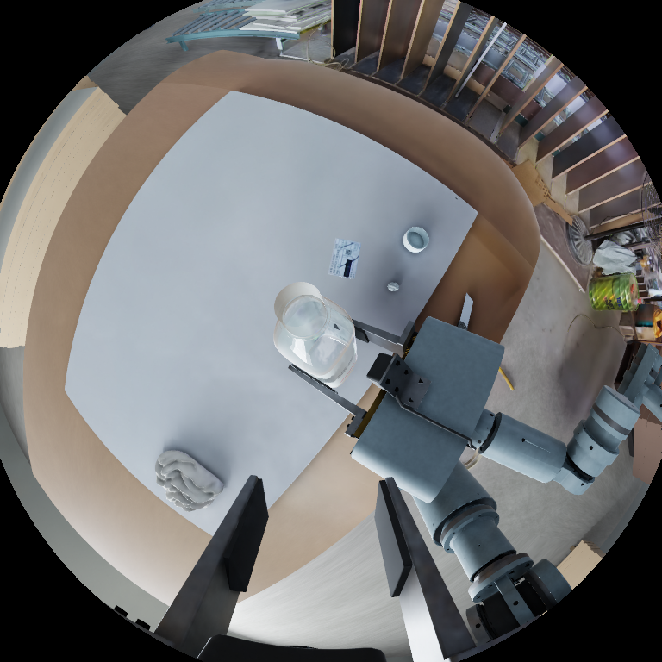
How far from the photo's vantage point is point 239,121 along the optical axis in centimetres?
34.8

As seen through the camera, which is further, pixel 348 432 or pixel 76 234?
pixel 76 234

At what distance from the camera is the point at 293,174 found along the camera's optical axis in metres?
0.355

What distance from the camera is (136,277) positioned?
362mm

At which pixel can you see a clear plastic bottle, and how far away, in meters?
[321,331], 0.172 meters

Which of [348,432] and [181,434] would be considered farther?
[181,434]

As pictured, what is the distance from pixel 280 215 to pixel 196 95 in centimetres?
51.8

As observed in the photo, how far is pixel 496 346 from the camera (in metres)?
0.185

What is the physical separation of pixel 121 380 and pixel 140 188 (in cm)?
43.1

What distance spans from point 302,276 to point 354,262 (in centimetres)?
8.2

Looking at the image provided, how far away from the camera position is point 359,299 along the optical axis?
365 millimetres

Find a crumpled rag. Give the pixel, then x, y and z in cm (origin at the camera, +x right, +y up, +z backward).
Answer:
(184, 483), at (-27.6, -28.8, -34.1)

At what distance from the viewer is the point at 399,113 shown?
38.6cm

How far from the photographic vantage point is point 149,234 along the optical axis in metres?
0.359

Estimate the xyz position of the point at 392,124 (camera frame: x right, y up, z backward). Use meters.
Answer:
(0.130, 0.435, -0.374)

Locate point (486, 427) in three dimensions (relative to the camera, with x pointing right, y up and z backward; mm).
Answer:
(129, -80, -163)

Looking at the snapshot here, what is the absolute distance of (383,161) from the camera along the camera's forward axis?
35.4 cm

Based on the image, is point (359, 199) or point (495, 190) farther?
point (495, 190)

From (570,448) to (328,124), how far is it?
591mm
